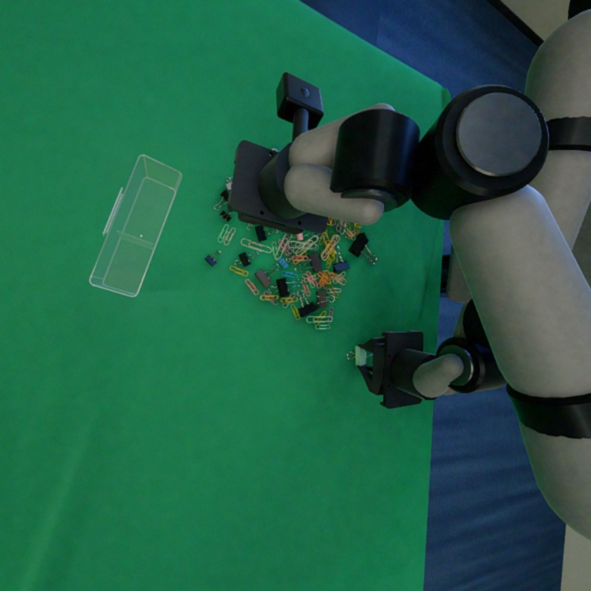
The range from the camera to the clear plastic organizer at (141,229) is 38.2 cm.
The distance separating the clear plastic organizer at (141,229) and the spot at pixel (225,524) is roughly 41.8 cm.
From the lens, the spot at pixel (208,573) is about 42.4 cm away.
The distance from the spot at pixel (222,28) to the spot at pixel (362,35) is 137.7 cm.
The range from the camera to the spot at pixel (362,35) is 142.7 cm.
